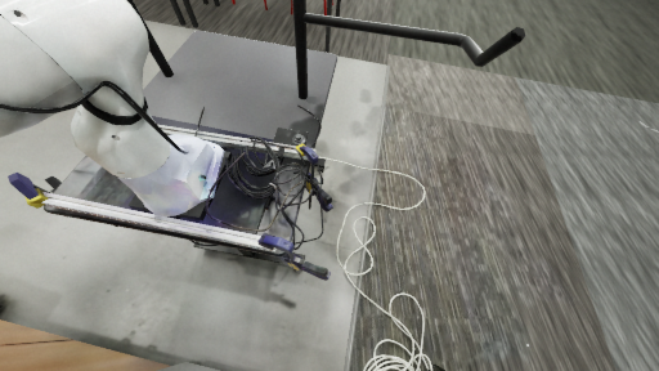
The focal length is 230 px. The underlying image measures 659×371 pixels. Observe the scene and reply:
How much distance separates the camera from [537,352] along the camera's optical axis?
3.681ft

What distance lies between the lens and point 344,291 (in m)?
1.204

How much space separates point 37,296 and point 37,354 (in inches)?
24.90

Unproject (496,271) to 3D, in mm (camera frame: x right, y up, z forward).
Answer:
(949, -488, 1309)

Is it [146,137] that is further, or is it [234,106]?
[234,106]

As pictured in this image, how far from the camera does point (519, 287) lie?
1271 millimetres

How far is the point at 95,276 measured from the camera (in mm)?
1166

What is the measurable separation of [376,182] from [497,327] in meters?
0.996

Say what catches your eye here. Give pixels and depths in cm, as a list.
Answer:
- wooden panel [7, 334]: 81.5 cm

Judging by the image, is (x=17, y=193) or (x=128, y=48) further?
(x=17, y=193)

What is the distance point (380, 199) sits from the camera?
1.498 meters

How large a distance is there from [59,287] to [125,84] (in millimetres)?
1467

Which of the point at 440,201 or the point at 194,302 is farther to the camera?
the point at 440,201

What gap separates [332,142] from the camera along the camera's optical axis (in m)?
1.717

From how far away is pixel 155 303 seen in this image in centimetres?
112.3

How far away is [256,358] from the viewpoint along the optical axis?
40.93 inches

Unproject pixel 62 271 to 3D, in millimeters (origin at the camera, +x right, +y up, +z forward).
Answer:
(-1357, -435, 1168)

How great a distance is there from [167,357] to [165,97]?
110.2 centimetres
